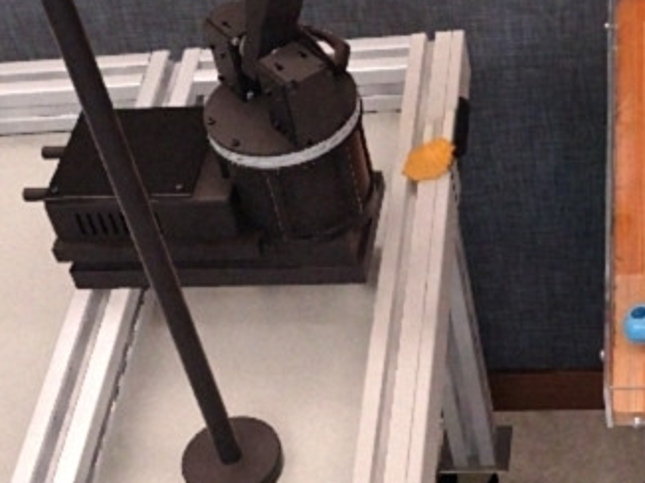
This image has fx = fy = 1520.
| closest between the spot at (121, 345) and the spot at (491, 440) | the spot at (121, 345) |
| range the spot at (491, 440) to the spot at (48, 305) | 0.50 m |
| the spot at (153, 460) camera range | 0.94 m |
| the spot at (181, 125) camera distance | 0.98 m |
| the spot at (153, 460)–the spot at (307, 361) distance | 0.11 m |
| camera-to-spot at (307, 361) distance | 0.97 m |
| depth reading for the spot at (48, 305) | 1.05 m |
